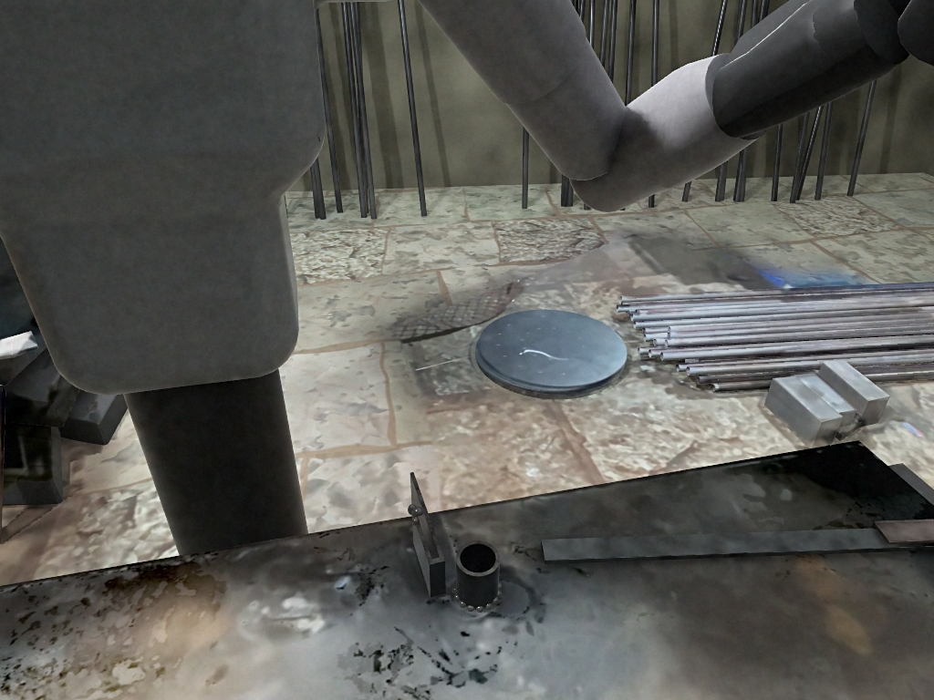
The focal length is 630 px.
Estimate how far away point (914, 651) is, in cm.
42.3
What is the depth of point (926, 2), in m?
0.37
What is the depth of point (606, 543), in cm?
49.1
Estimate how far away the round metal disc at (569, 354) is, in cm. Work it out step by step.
Physical span ~ 51.5 cm
Edges: (475, 354), (627, 354)
Span in the image = 627 - 475 = 152 px
Distance = focal length * physical span / span in the image = 630 * 51.5 / 152 = 213.5 cm
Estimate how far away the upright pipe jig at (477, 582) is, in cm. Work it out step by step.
Physical span ~ 4.8 cm
Edges: (477, 540), (477, 610)
Span in the image = 610 - 540 = 70 px
Distance = focal length * physical span / span in the image = 630 * 4.8 / 70 = 43.2 cm
